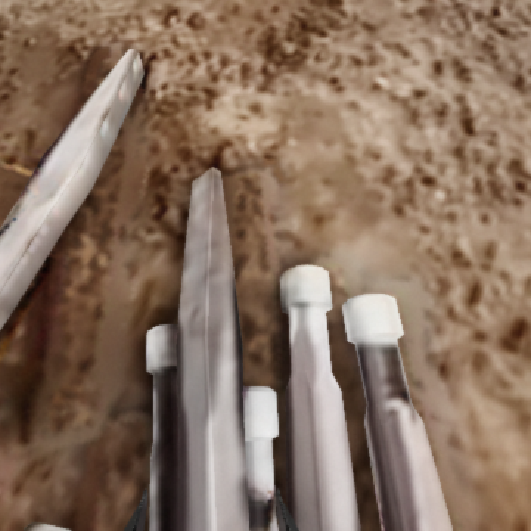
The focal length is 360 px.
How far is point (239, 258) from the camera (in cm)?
16.7
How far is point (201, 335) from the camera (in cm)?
12.5
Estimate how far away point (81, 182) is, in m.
0.170
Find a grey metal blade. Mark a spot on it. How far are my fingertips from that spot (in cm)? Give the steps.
Where the fingertips would meet: at (211, 497), depth ≈ 10.7 cm
Grey metal blade: at (217, 384), depth ≈ 11.9 cm
Ahead = object depth - fingertip depth = 11.9 - 10.7 = 1.2 cm
Right of the fingertips ≈ 0.2 cm
Down from the fingertips ≈ -2.9 cm
Straight-line distance = √(ahead² + right² + down²) = √(1.2² + 0.2² + (-2.9)²) = 3.1 cm
